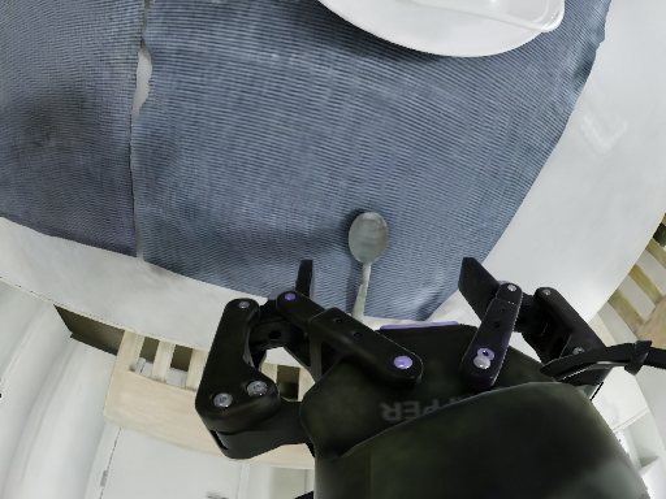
How far away along the pointing direction is the metal utensil from the gripper fingertips?
a: 24 cm b: 13 cm c: 7 cm d: 46 cm
c
I'm trying to aim at the surface at (639, 155) — tell me the sideways and up/down shift.
a: right 30 cm, then up 10 cm b: left 30 cm, then down 10 cm c: left 30 cm, then up 10 cm d: right 30 cm, then down 10 cm
a
How far must the arm move sideways so the gripper is aligned with the surface at (142, 298)?
a: right 27 cm b: left 27 cm
b
How much reach is still needed along the approach axis to get level with the surface at (639, 155)?
a: 6 cm b: 3 cm c: 4 cm
c
